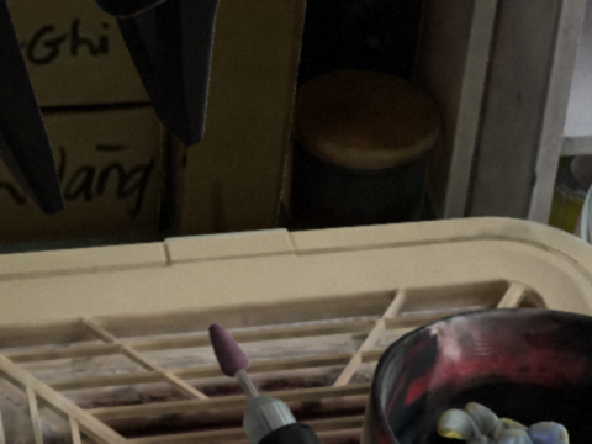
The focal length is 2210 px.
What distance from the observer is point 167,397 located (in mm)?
564

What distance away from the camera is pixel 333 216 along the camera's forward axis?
71.7 cm

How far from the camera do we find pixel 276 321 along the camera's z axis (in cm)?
58.9

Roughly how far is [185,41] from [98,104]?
0.992ft

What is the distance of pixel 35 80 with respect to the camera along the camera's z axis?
67.4 cm

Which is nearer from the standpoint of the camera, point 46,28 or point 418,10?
point 46,28

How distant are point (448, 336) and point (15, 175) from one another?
15.9 centimetres

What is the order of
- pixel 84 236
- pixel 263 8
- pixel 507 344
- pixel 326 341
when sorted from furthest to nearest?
1. pixel 84 236
2. pixel 263 8
3. pixel 326 341
4. pixel 507 344

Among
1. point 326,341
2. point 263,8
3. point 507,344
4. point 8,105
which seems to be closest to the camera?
point 8,105

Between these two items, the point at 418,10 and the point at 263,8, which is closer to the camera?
the point at 263,8

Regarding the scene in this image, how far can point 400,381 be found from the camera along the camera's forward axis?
52.2 centimetres

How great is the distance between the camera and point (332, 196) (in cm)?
71.2

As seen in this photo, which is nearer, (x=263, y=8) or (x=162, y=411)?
(x=162, y=411)

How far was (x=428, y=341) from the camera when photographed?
1.735 ft

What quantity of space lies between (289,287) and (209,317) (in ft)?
0.08

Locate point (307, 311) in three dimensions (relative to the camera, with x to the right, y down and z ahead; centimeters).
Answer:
(0.3, 2.4, 58.9)

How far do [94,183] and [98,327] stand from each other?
0.14m

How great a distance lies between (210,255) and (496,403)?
0.306 feet

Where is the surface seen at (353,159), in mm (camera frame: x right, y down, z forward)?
(18, -20, 702)

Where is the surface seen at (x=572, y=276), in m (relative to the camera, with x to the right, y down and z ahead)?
(0.075, 0.015, 0.601)

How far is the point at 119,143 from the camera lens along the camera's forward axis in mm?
694

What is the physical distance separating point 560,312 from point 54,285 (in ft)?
0.44

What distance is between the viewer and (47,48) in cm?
66.7
